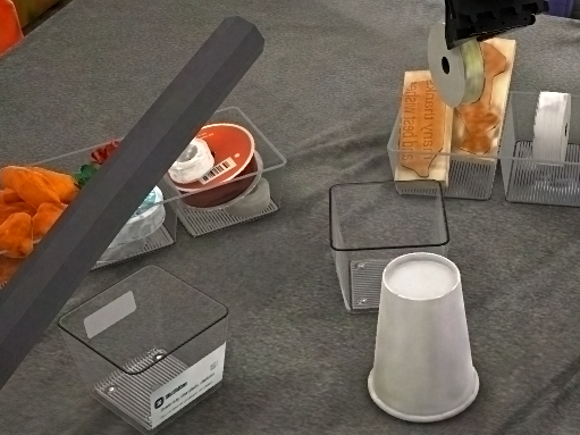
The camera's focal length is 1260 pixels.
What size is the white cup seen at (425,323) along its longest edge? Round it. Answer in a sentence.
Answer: Measured end to end, the white cup seen at (425,323) is approximately 0.13m.
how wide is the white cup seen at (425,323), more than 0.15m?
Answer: Nope.
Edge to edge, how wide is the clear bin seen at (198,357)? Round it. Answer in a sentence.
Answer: For the clear bin seen at (198,357), the width is 0.13m.
